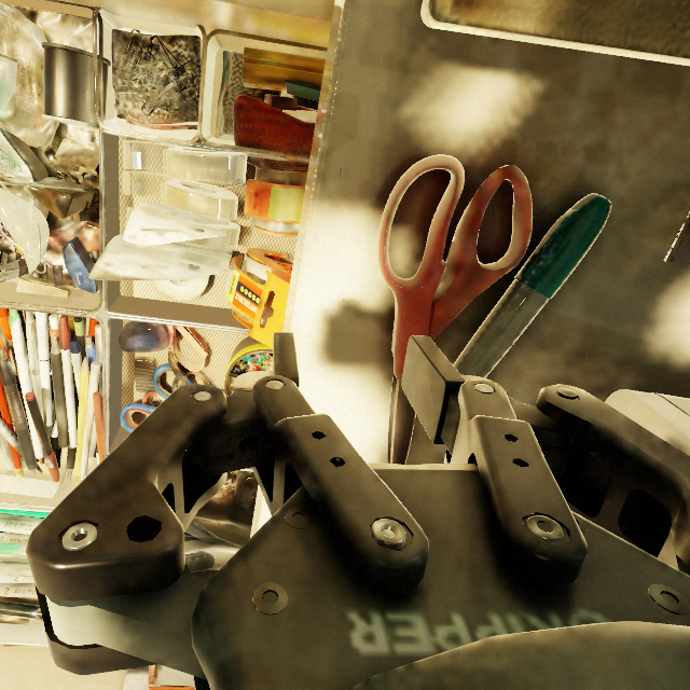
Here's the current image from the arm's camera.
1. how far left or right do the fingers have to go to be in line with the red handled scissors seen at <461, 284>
7.2 cm to the right
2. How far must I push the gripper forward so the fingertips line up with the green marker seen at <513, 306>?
7.4 cm
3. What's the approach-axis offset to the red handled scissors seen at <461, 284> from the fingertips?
7.5 cm
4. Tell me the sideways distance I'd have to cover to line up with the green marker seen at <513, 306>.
10.0 cm to the right
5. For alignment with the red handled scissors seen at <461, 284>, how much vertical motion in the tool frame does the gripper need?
0.4 cm up
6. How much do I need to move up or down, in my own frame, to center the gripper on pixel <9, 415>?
18.3 cm down
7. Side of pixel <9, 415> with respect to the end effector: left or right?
Left
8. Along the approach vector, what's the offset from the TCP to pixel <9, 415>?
25.9 cm
